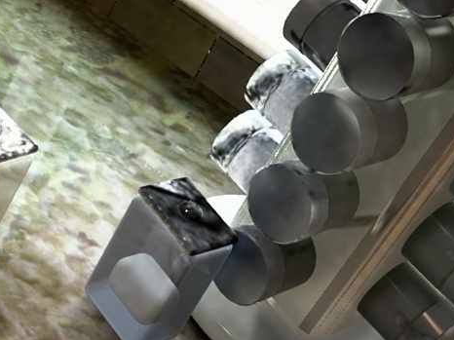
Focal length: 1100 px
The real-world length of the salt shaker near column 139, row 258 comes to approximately 0.10m.
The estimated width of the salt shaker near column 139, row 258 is 0.07m.
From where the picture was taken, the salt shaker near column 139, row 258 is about 0.67m away.
